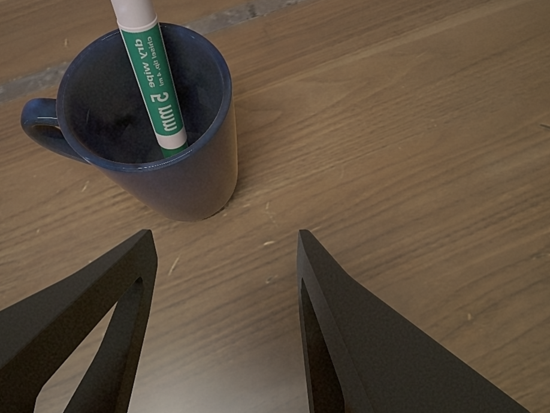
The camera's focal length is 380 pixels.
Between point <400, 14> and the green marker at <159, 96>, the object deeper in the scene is point <400, 14>.
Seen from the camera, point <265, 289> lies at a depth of 24.4 centimetres.
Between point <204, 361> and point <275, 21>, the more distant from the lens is point <275, 21>.
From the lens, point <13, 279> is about 24.5 centimetres away.
